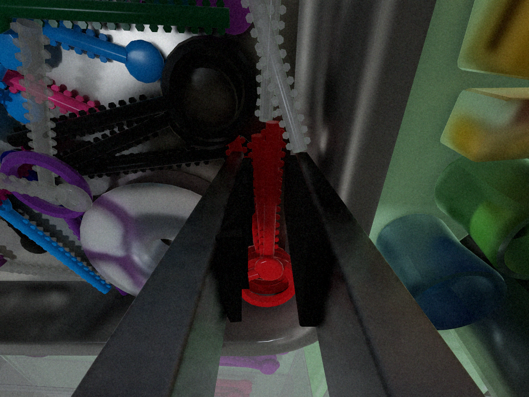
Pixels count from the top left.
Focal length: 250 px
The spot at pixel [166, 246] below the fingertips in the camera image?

Yes.

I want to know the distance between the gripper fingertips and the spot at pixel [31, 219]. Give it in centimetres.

10.1 cm.

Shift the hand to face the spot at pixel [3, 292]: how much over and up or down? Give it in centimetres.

Left 13.1 cm and down 6.5 cm.

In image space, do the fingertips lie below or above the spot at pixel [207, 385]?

Above.

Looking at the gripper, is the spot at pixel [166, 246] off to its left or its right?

Left.

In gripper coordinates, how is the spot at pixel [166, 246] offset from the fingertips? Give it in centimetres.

Left 4.4 cm, down 3.5 cm and forward 1.1 cm.

